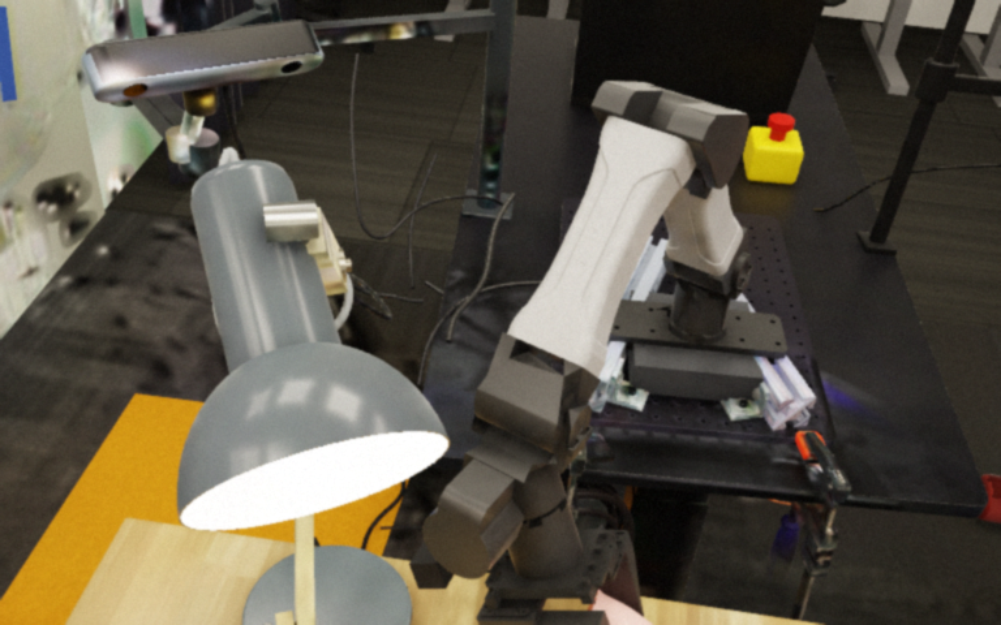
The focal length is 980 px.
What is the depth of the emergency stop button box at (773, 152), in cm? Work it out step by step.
True size ≈ 10.2 cm
Endpoints: (773, 113), (773, 181)
Size in the image = 181 - 113 = 68 px
Depth = focal length * true size / size in the image = 980 * 10.2 / 68 = 147.0 cm
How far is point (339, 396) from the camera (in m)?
0.438
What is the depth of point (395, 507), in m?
1.883
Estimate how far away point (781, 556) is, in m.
1.131
